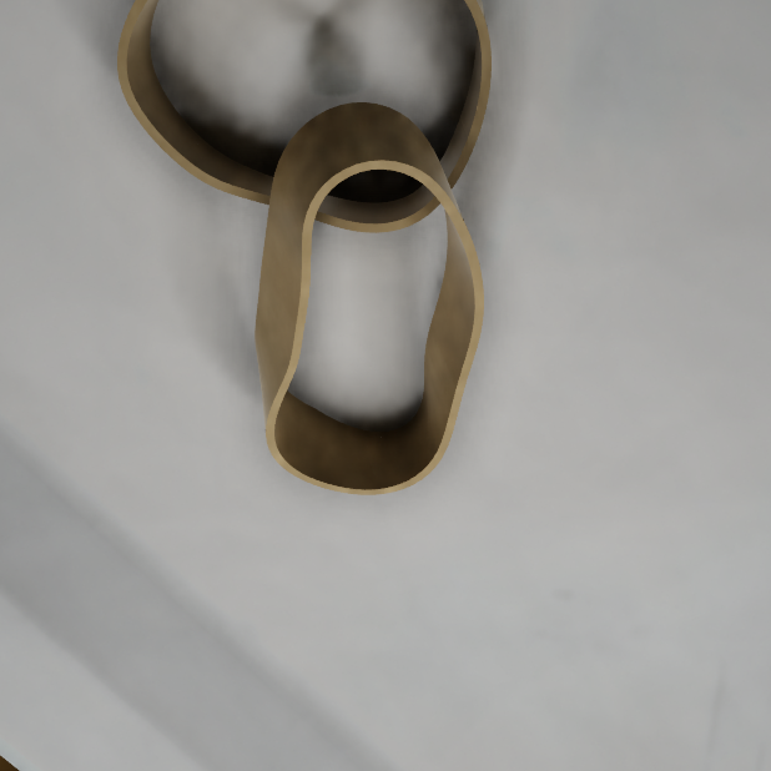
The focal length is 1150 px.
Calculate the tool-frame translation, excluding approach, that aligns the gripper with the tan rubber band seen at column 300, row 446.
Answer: Move 1 millimeter to the left and 33 millimeters down.
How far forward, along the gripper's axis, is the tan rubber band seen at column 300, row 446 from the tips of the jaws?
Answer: 68 millimeters in the pointing direction.
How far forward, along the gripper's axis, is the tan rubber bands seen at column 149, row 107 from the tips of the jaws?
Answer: 68 millimeters in the pointing direction.
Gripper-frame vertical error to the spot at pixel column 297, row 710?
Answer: The TCP, moving up or down in the gripper's frame to center on the spot at pixel column 297, row 710, needs to go 83 millimeters down.
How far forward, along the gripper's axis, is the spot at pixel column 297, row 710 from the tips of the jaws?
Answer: 75 millimeters in the pointing direction.
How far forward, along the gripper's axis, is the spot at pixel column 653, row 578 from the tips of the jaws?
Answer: 75 millimeters in the pointing direction.
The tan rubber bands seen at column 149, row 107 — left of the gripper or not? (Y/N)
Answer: Y
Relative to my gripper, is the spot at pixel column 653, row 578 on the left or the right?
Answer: Hmm, right.
